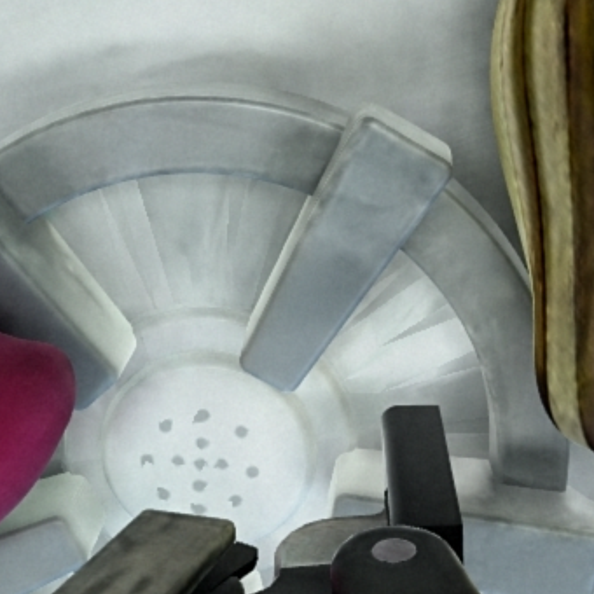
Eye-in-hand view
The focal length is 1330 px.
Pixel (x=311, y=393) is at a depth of 238 mm.
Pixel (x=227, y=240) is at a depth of 234 mm.
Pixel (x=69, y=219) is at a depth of 236 mm.
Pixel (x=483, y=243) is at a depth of 223 mm.
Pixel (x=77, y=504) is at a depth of 237 mm.
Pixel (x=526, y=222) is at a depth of 207 mm.
